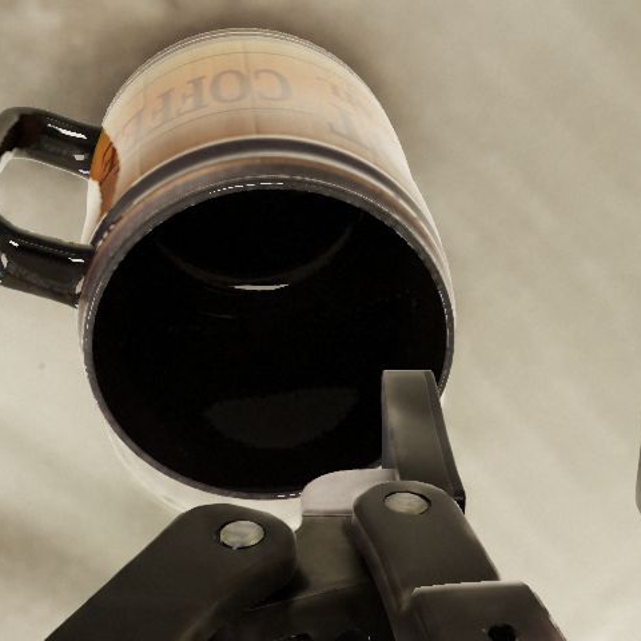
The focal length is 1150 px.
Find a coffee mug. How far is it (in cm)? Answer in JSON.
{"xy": [271, 217], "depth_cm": 35.4}
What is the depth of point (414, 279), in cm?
31.3
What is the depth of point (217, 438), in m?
0.302
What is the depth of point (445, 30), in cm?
33.4
